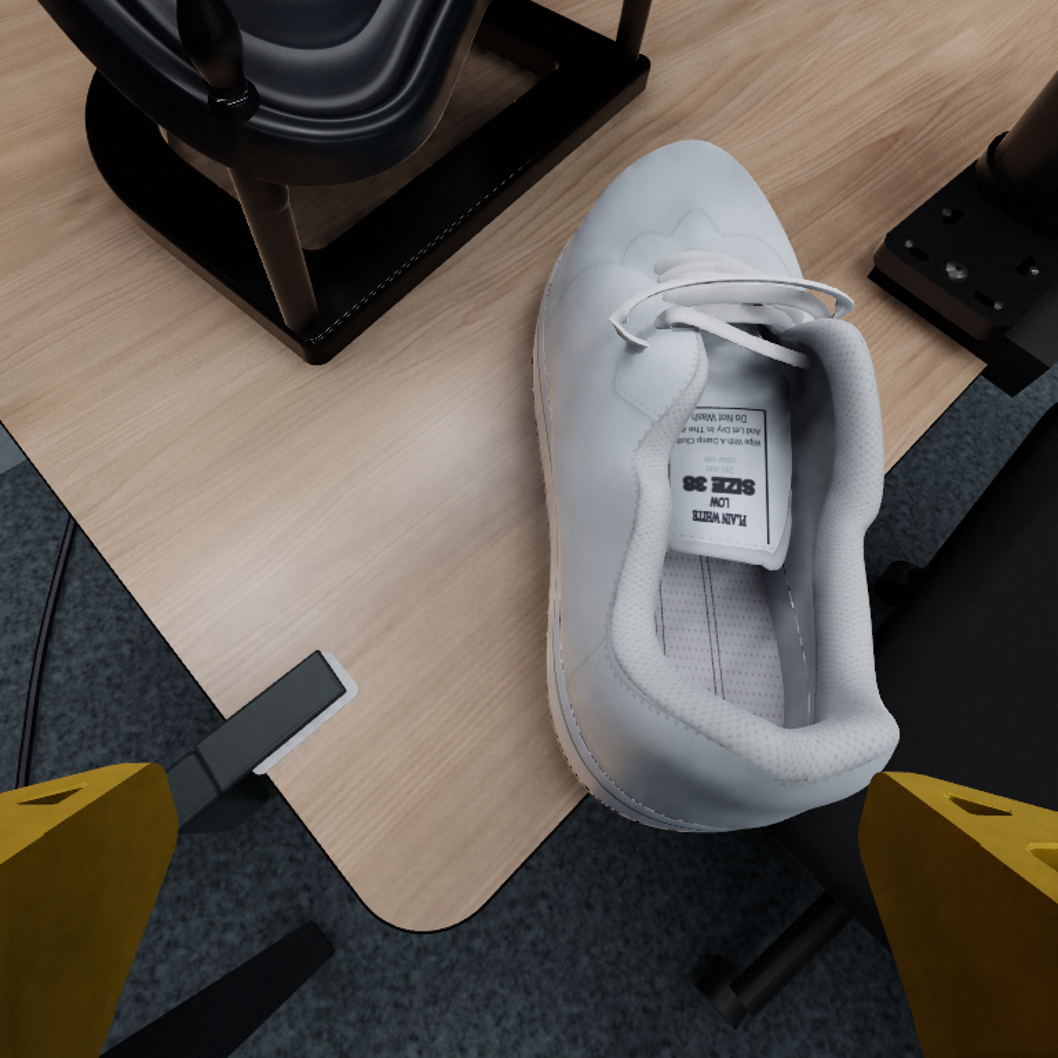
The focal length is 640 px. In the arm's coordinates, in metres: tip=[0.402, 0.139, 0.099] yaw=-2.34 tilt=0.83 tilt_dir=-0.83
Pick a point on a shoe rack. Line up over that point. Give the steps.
Shoe rack: at (265, 99)
Where the gripper would land: (496, 802)
Error right in the image ~ -0.082 m
Error up in the image ~ 0.199 m
Image right, in the arm's axes = (cos(yaw), sin(yaw)) = (cos(-2.34), sin(-2.34)) = (-0.696, -0.718)
Image up, in the arm's axes = (-sin(yaw), cos(yaw)) = (0.718, -0.696)
Move = error right * image right + error up * image up = -0.082 * (-0.696, -0.718) + 0.199 * (0.718, -0.696) = (0.200, -0.080) m
Goal = tip + move = (0.402, 0.139) + (0.200, -0.080) = (0.602, 0.059) m
Distance to move = sqrt(0.200**2 + (-0.080)**2) = 0.215 m
Already lined up (within 0.02 m)? 0.215 >= 0.02, so no
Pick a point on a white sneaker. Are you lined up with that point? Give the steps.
White sneaker: at (668, 412)
Where the gripper would land: (496, 802)
Error right in the image ~ 0.038 m
Error up in the image ~ 0.091 m
Image right, in the arm's axes = (cos(yaw), sin(yaw)) = (cos(-2.34), sin(-2.34)) = (-0.696, -0.718)
Image up, in the arm's axes = (-sin(yaw), cos(yaw)) = (0.718, -0.696)
Move = error right * image right + error up * image up = 0.038 * (-0.696, -0.718) + 0.091 * (0.718, -0.696) = (0.039, -0.091) m
Goal = tip + move = (0.402, 0.139) + (0.039, -0.091) = (0.441, 0.048) m
Distance to move = sqrt(0.039**2 + (-0.091)**2) = 0.099 m
Lined up (within 0.02 m)? 0.099 >= 0.02, so no
